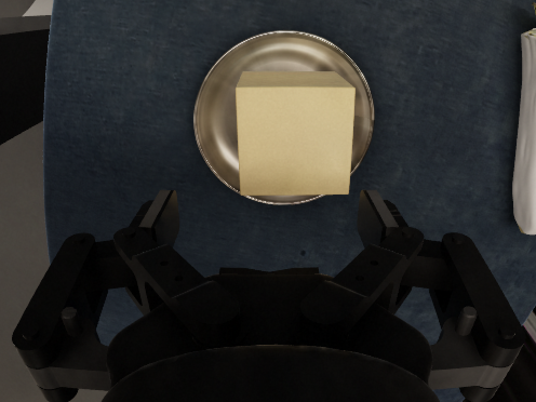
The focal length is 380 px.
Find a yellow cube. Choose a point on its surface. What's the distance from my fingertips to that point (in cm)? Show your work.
Where the fingertips would meet: at (268, 203), depth ≈ 18.1 cm
Yellow cube: at (317, 141), depth ≈ 22.7 cm
Ahead = object depth − fingertip depth = 22.7 − 18.1 = 4.6 cm
Right of the fingertips ≈ 2.9 cm
Down from the fingertips ≈ -3.1 cm
Straight-line distance = √(ahead² + right² + down²) = √(4.6² + 2.9² + (-3.1)²) = 6.3 cm
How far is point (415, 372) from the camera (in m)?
0.073
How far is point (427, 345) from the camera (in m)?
0.082
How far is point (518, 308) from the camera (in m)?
0.380
